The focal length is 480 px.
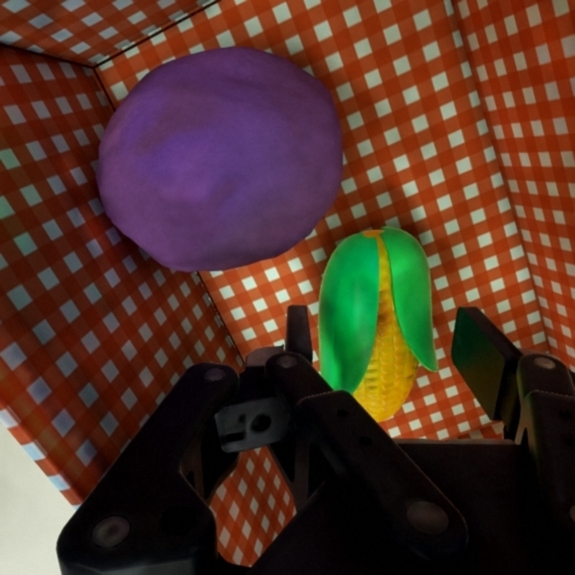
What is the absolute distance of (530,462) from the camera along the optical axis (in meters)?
0.09

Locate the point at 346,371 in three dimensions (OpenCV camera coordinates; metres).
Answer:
(0.022, 0.031, 0.174)

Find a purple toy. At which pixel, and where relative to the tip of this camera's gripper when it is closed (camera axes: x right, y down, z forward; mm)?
(258, 145), offset (-41, -52, -48)

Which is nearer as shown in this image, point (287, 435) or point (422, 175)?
point (287, 435)

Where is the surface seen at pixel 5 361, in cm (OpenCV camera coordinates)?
(-6.6, 1.7, 11.1)

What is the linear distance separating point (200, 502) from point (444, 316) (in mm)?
153

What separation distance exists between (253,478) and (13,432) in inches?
4.23

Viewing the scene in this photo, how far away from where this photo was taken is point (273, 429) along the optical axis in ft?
0.40

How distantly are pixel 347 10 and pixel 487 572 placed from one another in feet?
0.54

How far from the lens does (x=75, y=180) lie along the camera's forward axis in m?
0.15

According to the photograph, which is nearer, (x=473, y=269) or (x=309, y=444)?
(x=309, y=444)

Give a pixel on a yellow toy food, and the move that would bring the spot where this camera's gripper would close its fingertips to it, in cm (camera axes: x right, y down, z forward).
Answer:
[379,341], offset (0.0, 0.5, -0.3)

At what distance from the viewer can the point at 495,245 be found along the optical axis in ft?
0.64

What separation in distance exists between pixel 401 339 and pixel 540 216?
68 mm

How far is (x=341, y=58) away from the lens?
0.17 metres

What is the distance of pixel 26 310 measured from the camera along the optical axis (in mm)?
120

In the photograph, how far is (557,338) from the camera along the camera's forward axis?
203mm

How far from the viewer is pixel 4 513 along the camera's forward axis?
0.25 m

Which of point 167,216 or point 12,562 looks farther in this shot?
point 12,562
